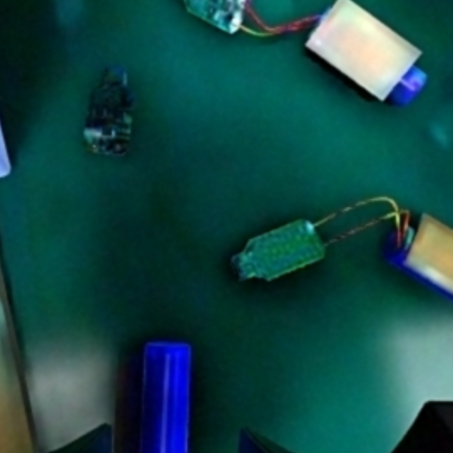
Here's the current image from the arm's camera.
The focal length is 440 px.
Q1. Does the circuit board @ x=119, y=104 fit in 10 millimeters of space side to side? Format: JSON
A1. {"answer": false}

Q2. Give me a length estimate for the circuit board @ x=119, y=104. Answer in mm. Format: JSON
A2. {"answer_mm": 41}

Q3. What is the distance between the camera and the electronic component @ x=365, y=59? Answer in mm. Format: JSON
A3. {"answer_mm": 209}

